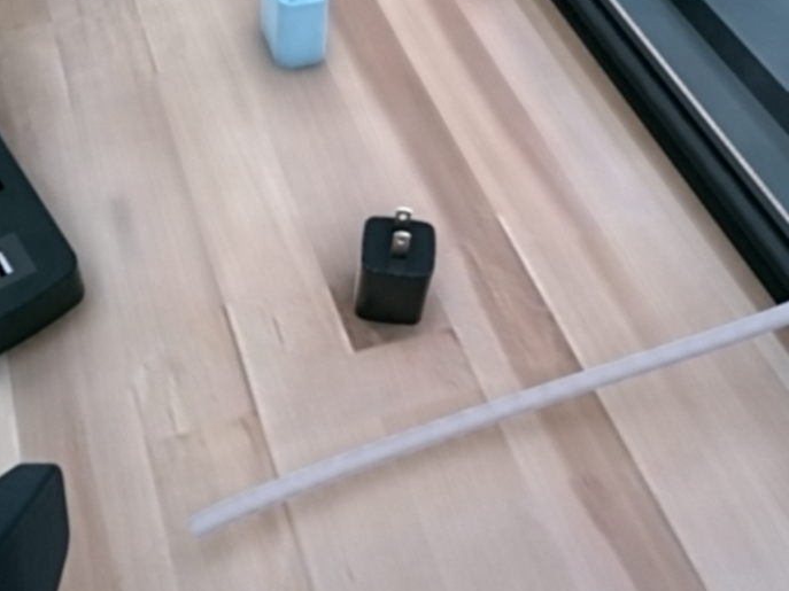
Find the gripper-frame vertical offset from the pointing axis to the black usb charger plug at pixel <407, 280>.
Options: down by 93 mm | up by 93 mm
down by 93 mm
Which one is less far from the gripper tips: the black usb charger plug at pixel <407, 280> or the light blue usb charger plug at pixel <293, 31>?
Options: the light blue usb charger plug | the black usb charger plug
the black usb charger plug
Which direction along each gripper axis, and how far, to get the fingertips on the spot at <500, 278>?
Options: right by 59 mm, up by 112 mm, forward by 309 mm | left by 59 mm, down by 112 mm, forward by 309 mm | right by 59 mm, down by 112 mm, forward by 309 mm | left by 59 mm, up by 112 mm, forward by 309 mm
right by 59 mm, down by 112 mm, forward by 309 mm
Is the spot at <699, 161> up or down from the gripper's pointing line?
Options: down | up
down
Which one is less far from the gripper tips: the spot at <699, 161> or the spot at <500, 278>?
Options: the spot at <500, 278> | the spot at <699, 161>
the spot at <500, 278>
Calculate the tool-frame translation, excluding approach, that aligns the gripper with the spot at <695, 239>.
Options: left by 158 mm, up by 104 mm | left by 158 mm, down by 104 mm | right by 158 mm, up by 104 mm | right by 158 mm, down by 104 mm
right by 158 mm, down by 104 mm
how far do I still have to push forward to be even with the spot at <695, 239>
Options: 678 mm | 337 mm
337 mm
